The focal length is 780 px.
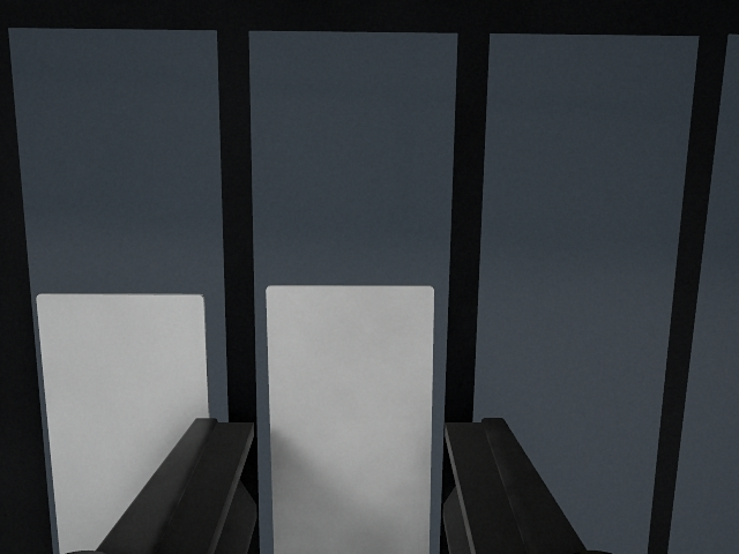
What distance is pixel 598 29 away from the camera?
151 mm

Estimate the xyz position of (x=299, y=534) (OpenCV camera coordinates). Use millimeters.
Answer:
(-15, 56, 171)

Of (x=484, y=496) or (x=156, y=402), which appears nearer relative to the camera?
(x=484, y=496)

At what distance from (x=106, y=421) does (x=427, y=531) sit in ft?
0.238

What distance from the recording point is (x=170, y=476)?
0.136 m

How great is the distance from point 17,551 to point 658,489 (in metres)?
0.144

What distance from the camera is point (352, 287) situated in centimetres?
15.8

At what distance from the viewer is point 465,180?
15.8 cm

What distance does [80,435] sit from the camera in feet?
0.544

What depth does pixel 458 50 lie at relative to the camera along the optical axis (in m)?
0.152

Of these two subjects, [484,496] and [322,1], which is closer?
[484,496]

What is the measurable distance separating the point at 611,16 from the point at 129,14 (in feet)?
0.305

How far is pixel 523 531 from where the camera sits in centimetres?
11.9

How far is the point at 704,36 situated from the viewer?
15.2 cm

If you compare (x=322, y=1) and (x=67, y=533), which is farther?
(x=67, y=533)

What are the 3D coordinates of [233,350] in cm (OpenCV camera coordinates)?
(-2.9, 1.6, 16.6)

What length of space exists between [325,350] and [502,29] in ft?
0.239

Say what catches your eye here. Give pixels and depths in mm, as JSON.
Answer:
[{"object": "blue-grey rectangular strip", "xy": [574, 383], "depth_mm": 165}]
